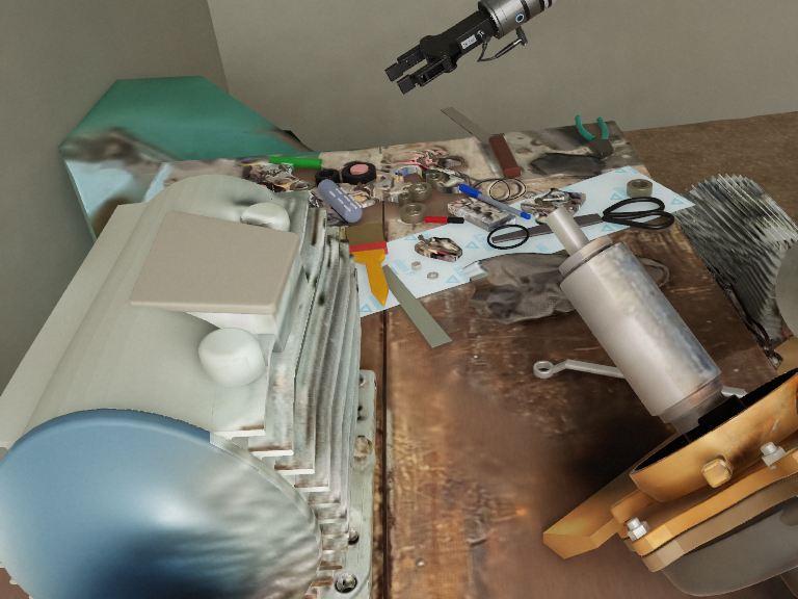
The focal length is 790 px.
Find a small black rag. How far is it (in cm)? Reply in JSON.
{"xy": [577, 166], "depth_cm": 114.8}
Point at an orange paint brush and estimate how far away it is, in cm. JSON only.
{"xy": [368, 241], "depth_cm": 104.0}
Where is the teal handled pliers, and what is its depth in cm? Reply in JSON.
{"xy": [600, 144], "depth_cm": 121.0}
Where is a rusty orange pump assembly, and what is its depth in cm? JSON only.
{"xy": [743, 485], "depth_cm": 45.6}
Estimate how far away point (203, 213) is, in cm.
67.3
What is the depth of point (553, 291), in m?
0.873
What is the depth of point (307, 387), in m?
0.577
